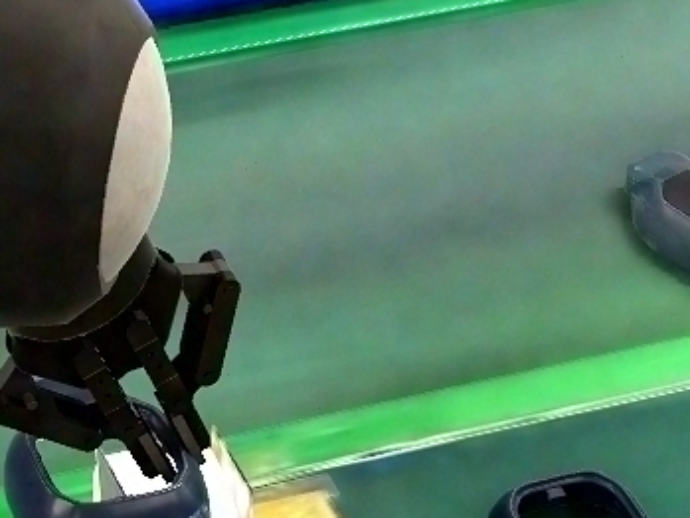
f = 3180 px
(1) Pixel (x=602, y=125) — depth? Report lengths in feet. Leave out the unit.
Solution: 6.8
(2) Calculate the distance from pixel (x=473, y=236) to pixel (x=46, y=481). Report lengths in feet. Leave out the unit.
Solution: 1.9
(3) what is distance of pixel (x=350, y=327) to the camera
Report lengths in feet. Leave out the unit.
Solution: 6.2
